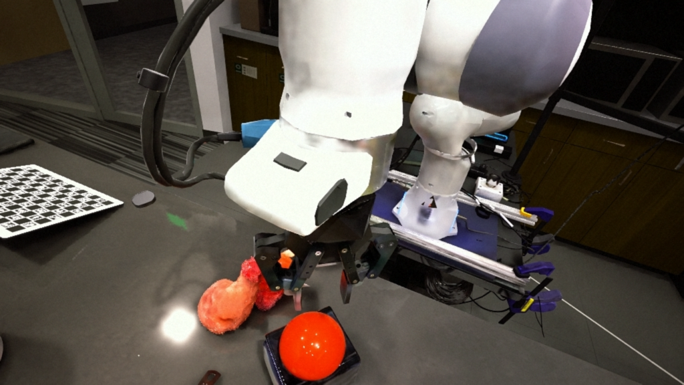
Which is farther away in this picture, the checkerboard calibration board at <25, 207> or the red-orange button at <290, 351>?

The checkerboard calibration board

Can you tell me which is farther away, the spot at pixel <234, 187> or the spot at pixel <502, 236>?

The spot at pixel <502, 236>

the depth at the spot at pixel <449, 272>?

806 millimetres

What is the Euclidean distance between the red-orange button at <290, 351> and the checkerboard calibration board at <25, 207>?

618 millimetres

